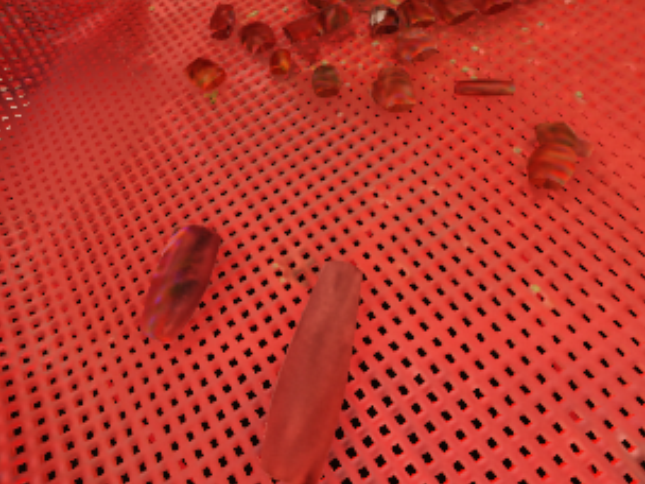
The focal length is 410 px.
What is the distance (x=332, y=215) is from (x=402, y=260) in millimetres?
30

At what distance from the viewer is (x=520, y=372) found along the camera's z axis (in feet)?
0.46

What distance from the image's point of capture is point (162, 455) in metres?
0.13

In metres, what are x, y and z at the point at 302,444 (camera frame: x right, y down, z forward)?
(-0.008, 0.057, 0.120)

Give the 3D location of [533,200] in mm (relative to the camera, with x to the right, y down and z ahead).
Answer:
(70, -15, 162)

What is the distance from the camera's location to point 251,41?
0.19 metres

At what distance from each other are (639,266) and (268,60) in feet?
0.53

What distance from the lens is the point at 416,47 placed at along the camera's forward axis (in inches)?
7.20

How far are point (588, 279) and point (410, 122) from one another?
82mm

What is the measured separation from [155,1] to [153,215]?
138 mm

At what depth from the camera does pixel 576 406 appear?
0.14 metres

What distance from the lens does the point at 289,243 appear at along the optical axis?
15.4cm

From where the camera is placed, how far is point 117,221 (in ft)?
0.52

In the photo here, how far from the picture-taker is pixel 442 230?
15.7 cm

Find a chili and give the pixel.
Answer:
(321, 374)
